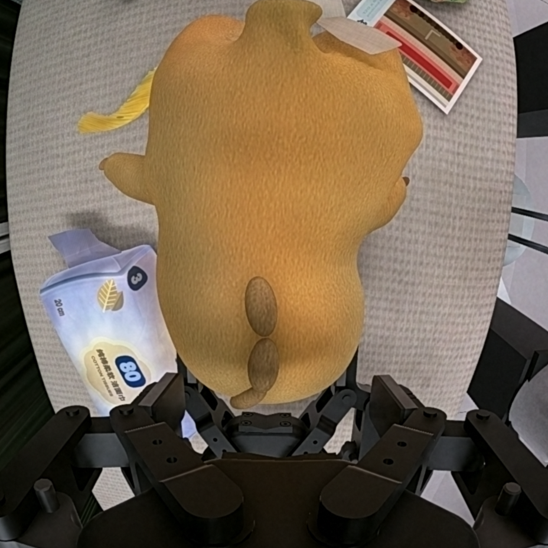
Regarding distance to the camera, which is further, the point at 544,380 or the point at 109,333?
the point at 544,380

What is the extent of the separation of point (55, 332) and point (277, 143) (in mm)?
403

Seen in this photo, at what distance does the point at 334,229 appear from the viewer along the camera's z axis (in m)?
0.122

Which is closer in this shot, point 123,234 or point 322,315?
point 322,315

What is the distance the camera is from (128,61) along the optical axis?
0.901 ft

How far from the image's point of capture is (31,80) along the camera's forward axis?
0.894ft

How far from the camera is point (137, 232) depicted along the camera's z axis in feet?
1.076

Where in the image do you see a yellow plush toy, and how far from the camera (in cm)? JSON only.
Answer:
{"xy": [254, 246], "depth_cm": 11.7}

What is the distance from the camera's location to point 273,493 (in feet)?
0.205

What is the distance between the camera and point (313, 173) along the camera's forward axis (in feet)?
0.364

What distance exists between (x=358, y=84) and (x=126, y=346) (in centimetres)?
27.7

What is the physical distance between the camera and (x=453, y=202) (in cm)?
31.5

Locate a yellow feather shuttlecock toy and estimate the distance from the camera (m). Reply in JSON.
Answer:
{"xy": [116, 121], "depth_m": 0.291}

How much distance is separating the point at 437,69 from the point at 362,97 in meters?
0.261

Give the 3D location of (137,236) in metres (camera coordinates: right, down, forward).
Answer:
(-0.144, -0.041, 0.329)

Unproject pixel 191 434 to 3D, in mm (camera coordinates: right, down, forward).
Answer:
(-88, 172, 319)

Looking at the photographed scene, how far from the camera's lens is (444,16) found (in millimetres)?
254

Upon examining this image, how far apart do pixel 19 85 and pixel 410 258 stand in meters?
0.505

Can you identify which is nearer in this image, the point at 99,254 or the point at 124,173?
the point at 124,173
